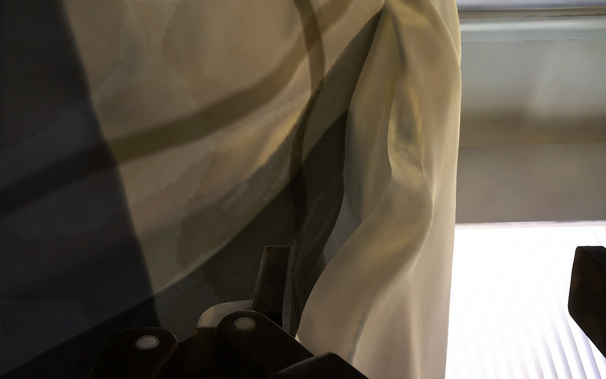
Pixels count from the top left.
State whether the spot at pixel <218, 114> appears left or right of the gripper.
Left.

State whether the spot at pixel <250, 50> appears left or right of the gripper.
Left.

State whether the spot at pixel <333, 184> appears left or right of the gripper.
Left.

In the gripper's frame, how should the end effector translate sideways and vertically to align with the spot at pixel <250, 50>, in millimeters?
You'd move 52 millimeters to the left and 59 millimeters up.

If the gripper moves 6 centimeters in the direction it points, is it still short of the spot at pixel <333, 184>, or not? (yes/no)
Yes

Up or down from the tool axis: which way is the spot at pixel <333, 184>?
Shift down.

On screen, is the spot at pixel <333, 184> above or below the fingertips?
In the photo, the spot at pixel <333, 184> is above the fingertips.

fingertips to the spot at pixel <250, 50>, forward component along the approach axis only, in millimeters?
The spot at pixel <250, 50> is 18 millimeters ahead.

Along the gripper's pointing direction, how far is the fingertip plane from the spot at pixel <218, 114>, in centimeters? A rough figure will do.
Approx. 1 centimeter.

